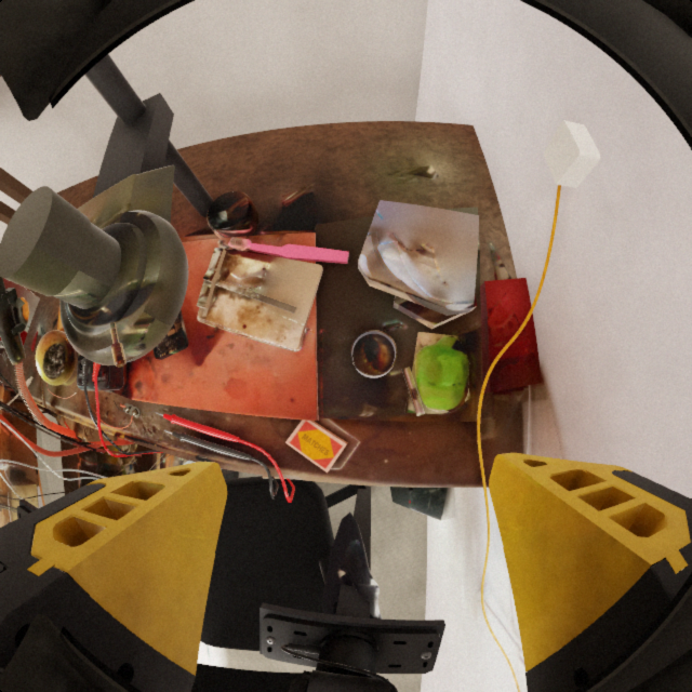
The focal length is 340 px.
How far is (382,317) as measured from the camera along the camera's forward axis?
33.3cm

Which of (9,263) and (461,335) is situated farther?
(461,335)

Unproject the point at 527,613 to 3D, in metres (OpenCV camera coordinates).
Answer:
(0.046, 0.068, 0.057)

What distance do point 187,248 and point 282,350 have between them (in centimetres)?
17.9

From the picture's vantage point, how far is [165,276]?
165mm

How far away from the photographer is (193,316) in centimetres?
34.3

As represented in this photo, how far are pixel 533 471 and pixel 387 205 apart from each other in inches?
11.94

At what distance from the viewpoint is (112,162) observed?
0.20 m

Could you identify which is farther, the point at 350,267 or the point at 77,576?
the point at 350,267

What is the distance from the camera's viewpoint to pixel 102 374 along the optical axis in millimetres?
312

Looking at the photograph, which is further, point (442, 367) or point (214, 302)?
point (214, 302)

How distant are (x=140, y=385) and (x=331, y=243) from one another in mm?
271

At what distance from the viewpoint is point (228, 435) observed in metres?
0.33

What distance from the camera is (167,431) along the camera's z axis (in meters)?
0.34

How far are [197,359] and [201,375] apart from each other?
18 millimetres

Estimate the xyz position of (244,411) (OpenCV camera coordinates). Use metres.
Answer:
(-0.101, 0.065, 0.321)

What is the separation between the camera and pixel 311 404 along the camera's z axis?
1.043 ft
